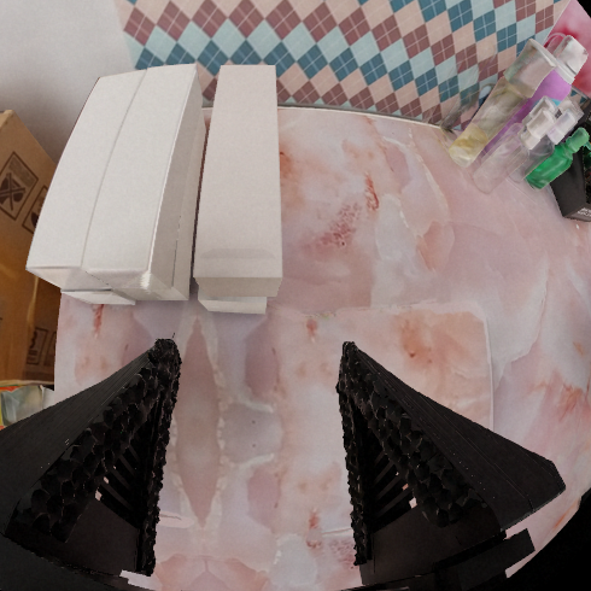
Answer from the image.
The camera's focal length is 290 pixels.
the small clear spray bottle at (486, 177) z distance from camera ... 24.6 centimeters
depth order the white box at (249, 113) vs the spot at pixel (23, 320) - farther ... the spot at pixel (23, 320)
Distance (the small clear spray bottle at (486, 177), the spot at pixel (567, 144)) ... 13.9 centimeters
